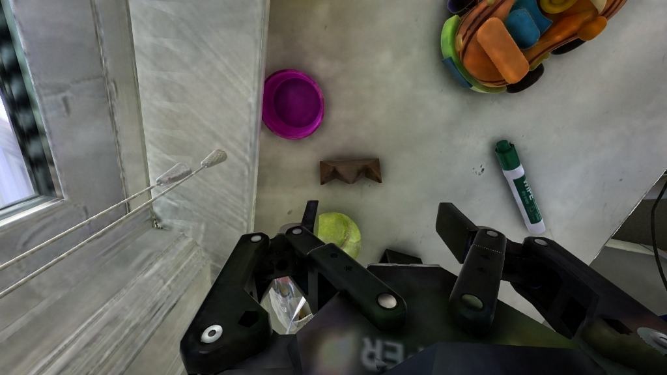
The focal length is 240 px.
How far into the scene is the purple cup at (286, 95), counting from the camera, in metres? I'd estimate 0.235 m.
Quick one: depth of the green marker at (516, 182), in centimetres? It's 24.8 cm away.
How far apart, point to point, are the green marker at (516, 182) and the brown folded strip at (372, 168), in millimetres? 151 mm or so.
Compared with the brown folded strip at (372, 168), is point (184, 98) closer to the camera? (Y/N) Y.
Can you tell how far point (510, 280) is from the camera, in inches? That's 4.5 in.
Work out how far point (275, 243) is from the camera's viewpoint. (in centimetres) Depth: 11.7 cm.
